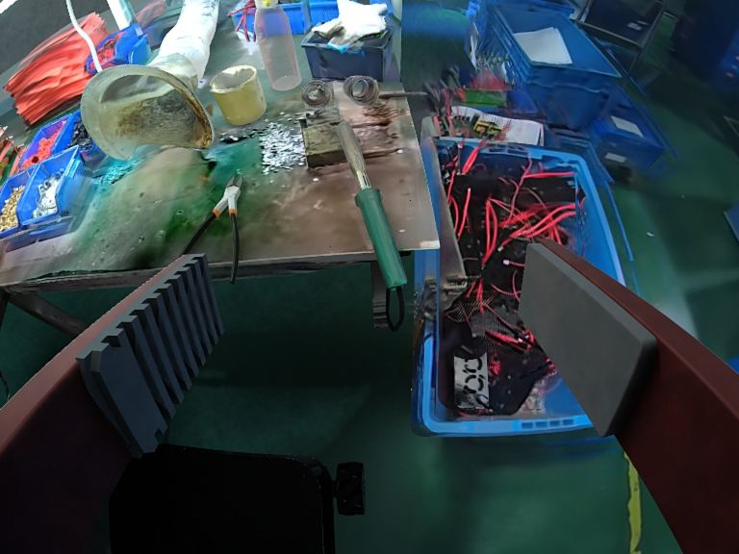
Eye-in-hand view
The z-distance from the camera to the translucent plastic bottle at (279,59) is 47.3cm.
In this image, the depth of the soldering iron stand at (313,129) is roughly 45.6cm.
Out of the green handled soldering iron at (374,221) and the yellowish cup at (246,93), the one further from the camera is the yellowish cup.
